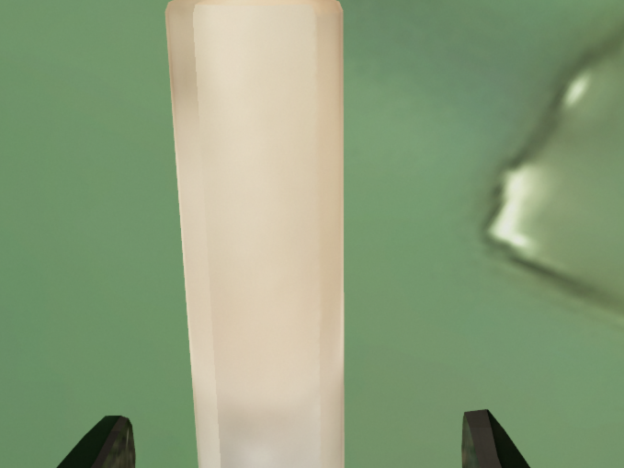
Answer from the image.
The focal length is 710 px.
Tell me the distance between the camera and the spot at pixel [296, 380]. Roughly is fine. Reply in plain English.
About 14 cm.
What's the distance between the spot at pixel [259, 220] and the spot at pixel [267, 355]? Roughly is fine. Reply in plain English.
Roughly 3 cm in a straight line.
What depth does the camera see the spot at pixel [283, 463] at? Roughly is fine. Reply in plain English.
Approximately 14 cm.
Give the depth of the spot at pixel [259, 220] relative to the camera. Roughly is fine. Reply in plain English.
Approximately 13 cm.
